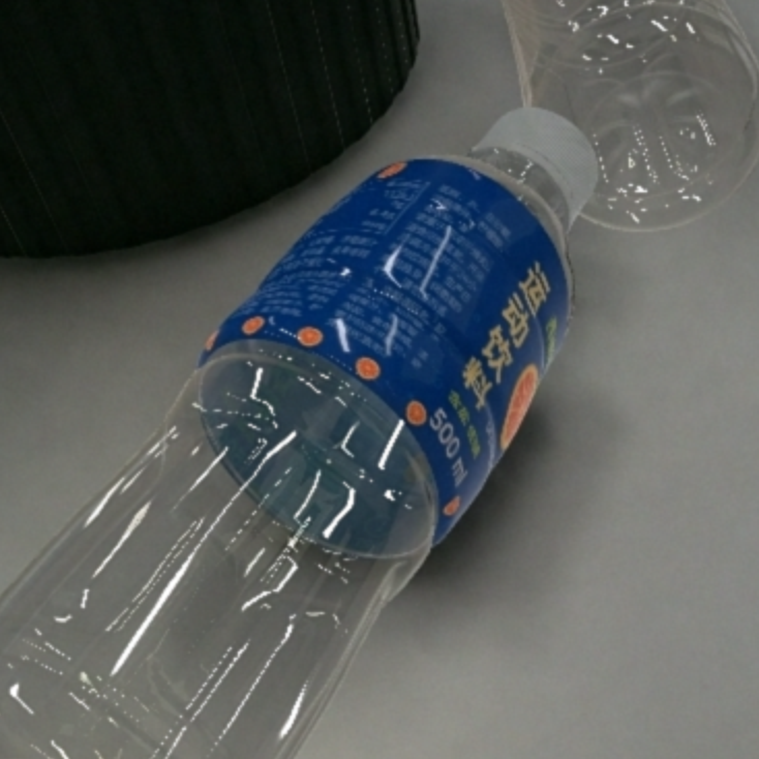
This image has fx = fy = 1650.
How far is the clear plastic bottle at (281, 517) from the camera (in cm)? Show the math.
Actual size ~ 5.6 cm
Edges: (164, 419), (384, 605)
Size in the image = sqrt((384 - 164)**2 + (605 - 419)**2) = 288 px
Distance = focal length * actual size / size in the image = 1650 * 5.6 / 288 = 32.1 cm
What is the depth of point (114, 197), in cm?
46.2
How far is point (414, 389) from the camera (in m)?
0.33
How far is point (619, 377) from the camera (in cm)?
40.0
